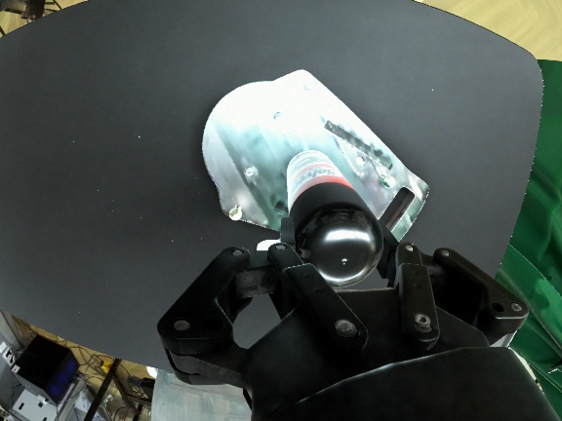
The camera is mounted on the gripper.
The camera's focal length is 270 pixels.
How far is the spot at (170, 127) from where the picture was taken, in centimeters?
Close to 30.6 cm.
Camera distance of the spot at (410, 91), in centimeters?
About 28.5 cm from the camera.
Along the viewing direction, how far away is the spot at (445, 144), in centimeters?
It's roughly 30.7 cm from the lens.
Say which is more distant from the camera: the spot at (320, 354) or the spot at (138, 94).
The spot at (138, 94) is further away.
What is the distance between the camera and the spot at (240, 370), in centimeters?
6.9 cm, roughly.
